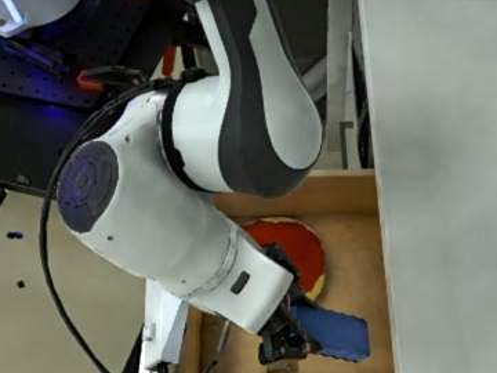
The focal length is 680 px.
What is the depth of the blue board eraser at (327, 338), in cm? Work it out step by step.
True size ≈ 5.6 cm
Edge pixels: (324, 356), (334, 310)
Size in pixels = sqrt((334 - 324)^2 + (356 - 310)^2) = 47 px
Depth = focal length * true size / size in pixels = 680 * 5.6 / 47 = 81.0 cm
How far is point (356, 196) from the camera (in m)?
1.003
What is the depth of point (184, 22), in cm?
112.9
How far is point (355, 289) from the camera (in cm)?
96.9
